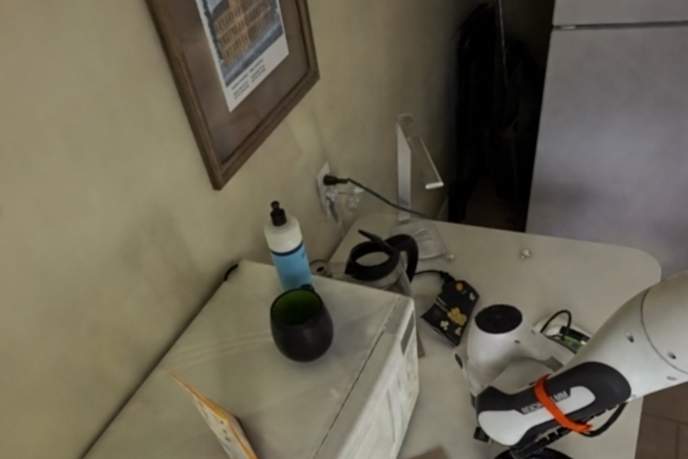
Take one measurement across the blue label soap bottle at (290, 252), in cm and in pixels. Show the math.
Actual span ≈ 5.8 cm
Edges: (272, 257), (304, 249)
Span in the image = √((304 − 272)² + (257 − 249)²) = 33 px
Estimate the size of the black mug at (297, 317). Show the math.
Actual span ≈ 12.6 cm
Edges: (286, 291), (315, 360)
Span in the image = √((315 − 286)² + (360 − 291)²) = 75 px
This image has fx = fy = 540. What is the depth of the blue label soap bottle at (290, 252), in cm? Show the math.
Distance = focal length × actual span / span in the image = 540 × 5.8 / 33 = 94.9 cm
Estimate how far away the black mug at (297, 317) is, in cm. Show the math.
Distance = focal length × actual span / span in the image = 540 × 12.6 / 75 = 90.7 cm
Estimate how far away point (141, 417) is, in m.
0.93
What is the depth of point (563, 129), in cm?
180.4
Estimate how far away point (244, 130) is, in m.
1.10
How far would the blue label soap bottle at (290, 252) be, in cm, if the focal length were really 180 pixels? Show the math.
Distance = focal length × actual span / span in the image = 180 × 5.8 / 33 = 31.6 cm
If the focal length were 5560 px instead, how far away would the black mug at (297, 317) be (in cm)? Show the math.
Distance = focal length × actual span / span in the image = 5560 × 12.6 / 75 = 934.1 cm
